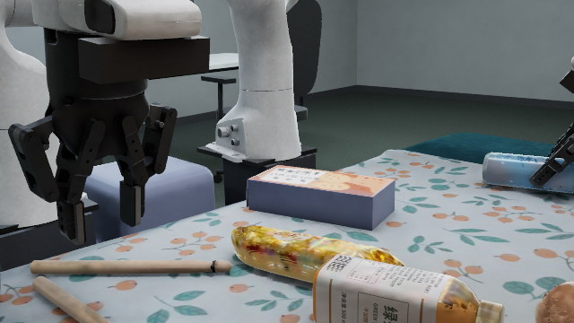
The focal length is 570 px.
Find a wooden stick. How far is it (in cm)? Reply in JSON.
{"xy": [100, 269], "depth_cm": 66.1}
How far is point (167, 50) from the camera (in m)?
0.392
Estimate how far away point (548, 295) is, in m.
0.466
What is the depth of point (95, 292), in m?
0.624
